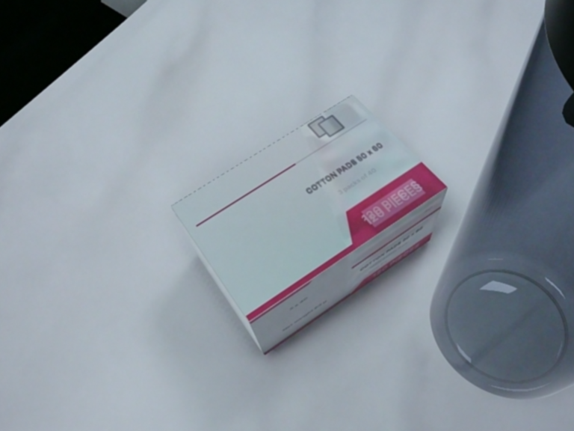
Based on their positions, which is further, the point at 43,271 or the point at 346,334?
the point at 43,271

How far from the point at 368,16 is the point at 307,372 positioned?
279 mm

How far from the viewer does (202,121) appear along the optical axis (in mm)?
395

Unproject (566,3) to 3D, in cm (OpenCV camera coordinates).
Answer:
(4.8, -3.7, 9.6)

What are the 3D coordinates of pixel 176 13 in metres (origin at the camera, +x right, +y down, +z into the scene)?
(-0.093, -0.169, 0.451)

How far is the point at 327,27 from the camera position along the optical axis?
42.9cm

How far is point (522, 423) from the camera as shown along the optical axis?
28.4cm

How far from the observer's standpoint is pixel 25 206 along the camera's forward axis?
372mm

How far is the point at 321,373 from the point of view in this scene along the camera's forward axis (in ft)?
0.99

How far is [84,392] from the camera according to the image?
308mm

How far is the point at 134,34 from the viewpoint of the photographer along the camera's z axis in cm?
44.4

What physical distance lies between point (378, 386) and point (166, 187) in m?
0.19

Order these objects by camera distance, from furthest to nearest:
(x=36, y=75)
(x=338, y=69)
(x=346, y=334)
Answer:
(x=36, y=75) > (x=338, y=69) > (x=346, y=334)

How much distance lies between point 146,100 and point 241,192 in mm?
164

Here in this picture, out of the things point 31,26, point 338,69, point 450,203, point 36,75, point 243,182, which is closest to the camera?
point 243,182

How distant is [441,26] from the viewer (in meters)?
0.42

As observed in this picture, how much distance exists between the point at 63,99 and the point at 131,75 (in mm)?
56

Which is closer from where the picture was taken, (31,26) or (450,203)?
(450,203)

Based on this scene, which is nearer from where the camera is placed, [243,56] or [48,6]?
[243,56]

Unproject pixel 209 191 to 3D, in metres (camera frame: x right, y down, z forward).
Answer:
(-0.042, -0.013, 0.291)

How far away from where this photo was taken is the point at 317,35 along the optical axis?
42.6 cm

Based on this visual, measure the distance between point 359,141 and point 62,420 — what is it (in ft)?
0.75
